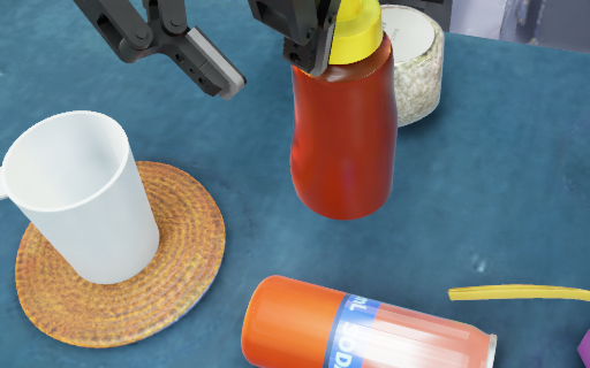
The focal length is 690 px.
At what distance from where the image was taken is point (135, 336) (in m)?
0.464

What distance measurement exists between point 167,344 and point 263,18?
262mm

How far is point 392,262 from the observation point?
48.4 centimetres

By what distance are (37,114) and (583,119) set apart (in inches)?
17.92

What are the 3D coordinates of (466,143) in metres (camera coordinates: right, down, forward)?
(0.133, -0.032, 0.541)

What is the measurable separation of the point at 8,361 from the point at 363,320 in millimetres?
246

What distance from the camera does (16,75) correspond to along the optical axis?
2.096 feet

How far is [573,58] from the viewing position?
22.97 inches

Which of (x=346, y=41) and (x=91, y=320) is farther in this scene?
(x=91, y=320)

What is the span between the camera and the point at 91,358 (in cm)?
46.4

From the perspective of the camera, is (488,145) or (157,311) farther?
(488,145)

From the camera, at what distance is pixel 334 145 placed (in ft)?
1.207

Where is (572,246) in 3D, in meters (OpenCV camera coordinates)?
(0.191, 0.043, 0.478)

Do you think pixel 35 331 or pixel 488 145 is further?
pixel 488 145

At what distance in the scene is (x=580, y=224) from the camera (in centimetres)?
48.8

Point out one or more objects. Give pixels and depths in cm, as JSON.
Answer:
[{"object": "yellow tape measure", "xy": [530, 290], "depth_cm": 40.0}, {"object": "white cup", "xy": [119, 228], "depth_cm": 44.4}, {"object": "brown woven round coaster", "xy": [55, 294], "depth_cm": 49.0}]

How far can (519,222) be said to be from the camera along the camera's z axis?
19.44 inches

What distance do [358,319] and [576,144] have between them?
0.806 feet
